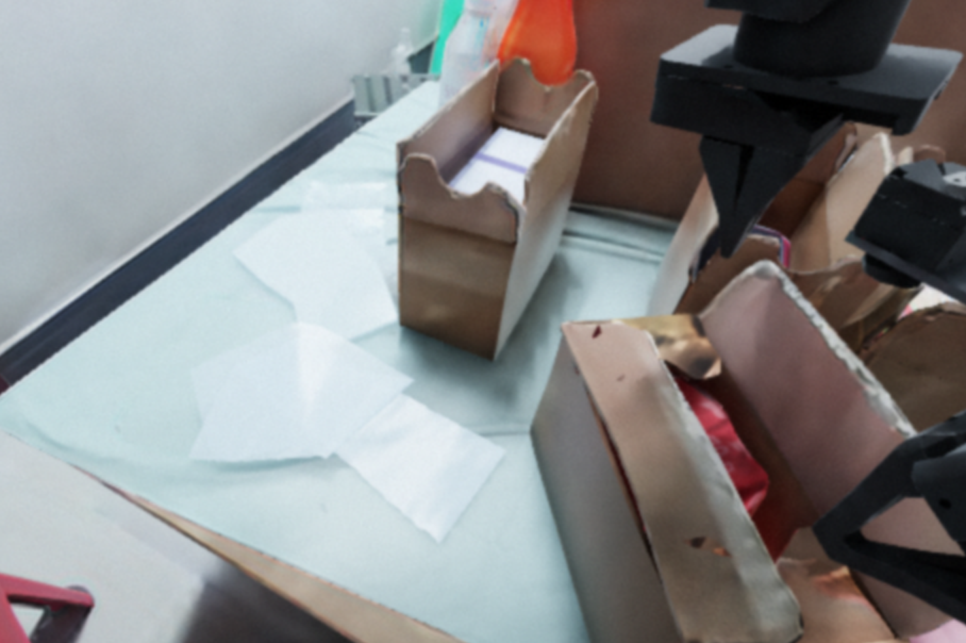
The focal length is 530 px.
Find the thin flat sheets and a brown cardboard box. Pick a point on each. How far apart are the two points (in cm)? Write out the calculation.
Thin flat sheets: at (323, 404), depth ≈ 43.8 cm
Brown cardboard box: at (480, 232), depth ≈ 41.9 cm
Difference across the image ≈ 18.8 cm
Depth difference = 43.8 − 41.9 = 1.9 cm
Total distance = √(difference across the image² + depth difference²) = √(18.8² + 1.9²) = 18.9 cm
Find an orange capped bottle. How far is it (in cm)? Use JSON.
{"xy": [540, 4], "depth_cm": 50.6}
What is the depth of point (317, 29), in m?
1.454
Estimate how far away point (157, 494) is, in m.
0.414
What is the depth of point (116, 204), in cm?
110.2
